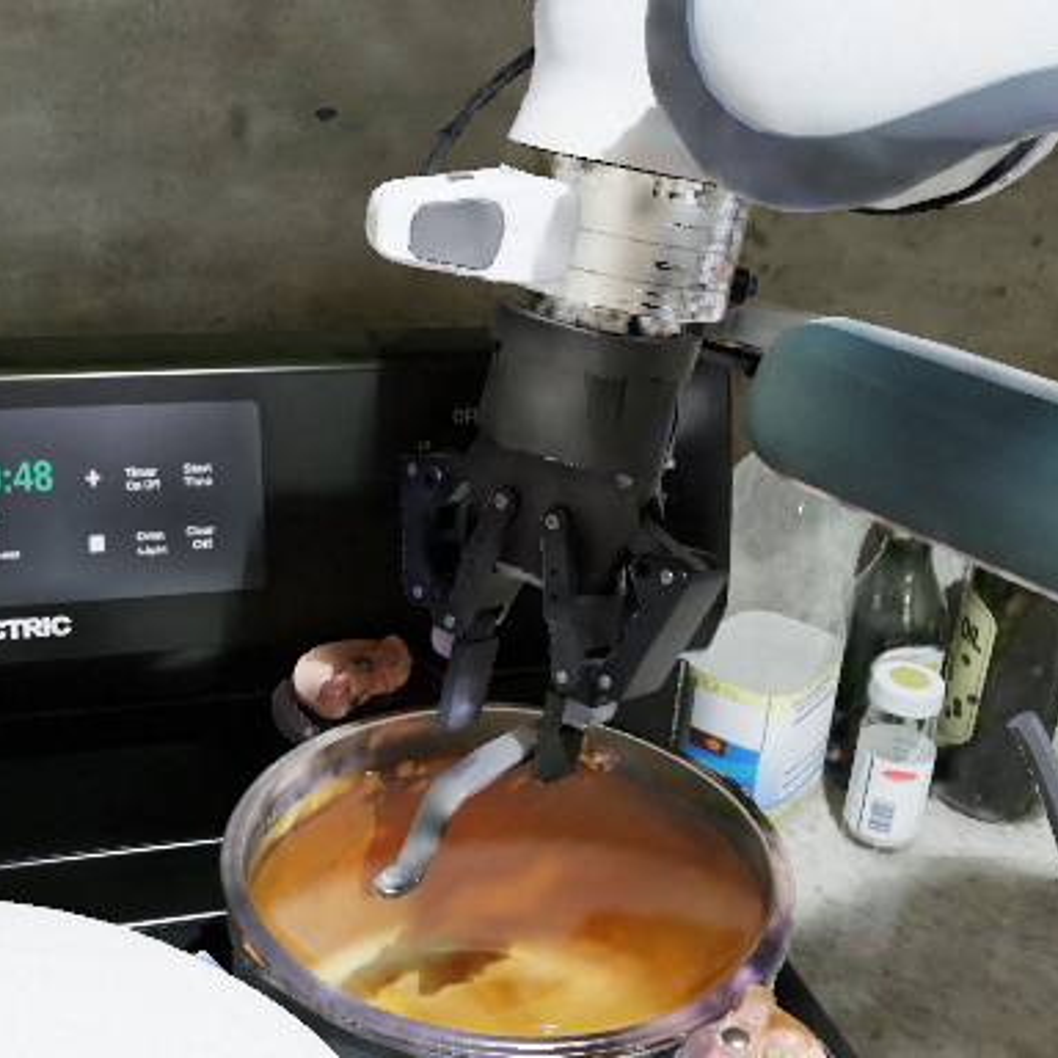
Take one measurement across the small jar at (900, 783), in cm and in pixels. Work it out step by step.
Actual span ≈ 4.5 cm
Edge pixels: (851, 774), (928, 789)
Span in the image = √((928 - 851)² + (789 - 774)²) = 78 px
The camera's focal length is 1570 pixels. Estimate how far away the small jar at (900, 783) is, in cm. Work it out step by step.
Distance from the camera = focal length × actual span / span in the image = 1570 × 4.5 / 78 = 90.6 cm
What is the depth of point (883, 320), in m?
0.96
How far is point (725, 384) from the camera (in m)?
0.81
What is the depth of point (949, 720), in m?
1.00
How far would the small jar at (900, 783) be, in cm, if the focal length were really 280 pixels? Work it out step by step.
Distance from the camera = focal length × actual span / span in the image = 280 × 4.5 / 78 = 16.2 cm
